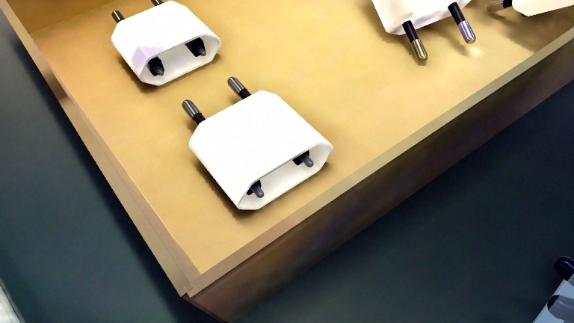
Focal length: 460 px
Q1. Which one's nearer, the surface at x=69, y=47 or the white housing @ x=241, y=155?
A1. The white housing @ x=241, y=155

Q2. Compute the depth of the surface at x=179, y=161 in camera coordinates. Answer in mm.
A2. 158 millimetres

Q3. Where along the depth axis is the surface at x=230, y=171, counting from the camera, in mm?
A3. 137 millimetres

Q4. The surface at x=164, y=310 is how far from the camera, in mm?
A4. 128 millimetres

Q5. Distance of the surface at x=202, y=39 from the lens, in mm?
A5. 194 millimetres

